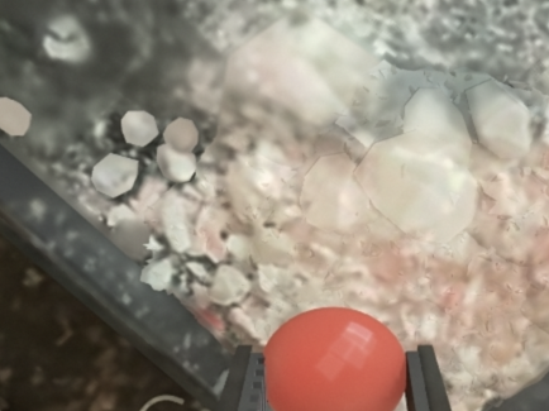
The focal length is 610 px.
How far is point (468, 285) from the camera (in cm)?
22.9
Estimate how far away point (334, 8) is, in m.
0.207
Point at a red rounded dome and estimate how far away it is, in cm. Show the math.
Pixel: (328, 371)
Edge pixels: (265, 379), (406, 367)
Apparent span = √((406 - 265)² + (379 - 367)²) = 142 px
True span ≈ 3.2 cm
Depth = focal length × true span / apparent span = 610 × 3.2 / 142 = 13.7 cm
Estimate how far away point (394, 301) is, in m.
0.230
